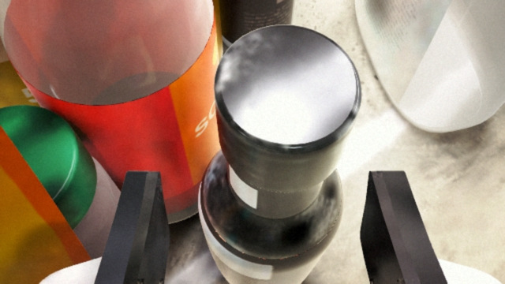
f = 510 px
How far forward of the tool tip is the point at column 293, row 20, along the tool axis?
188 mm.

How far from the camera would you say the point at column 70, row 144 is?
152 mm.

Is the point at column 282, row 76 beyond where the jaws end up after a 20 mm advance along their pointing direction? Return a boolean.
False

State the lateral offset of the point at column 293, row 20 with respect to the gripper tips.
Right 20 mm.

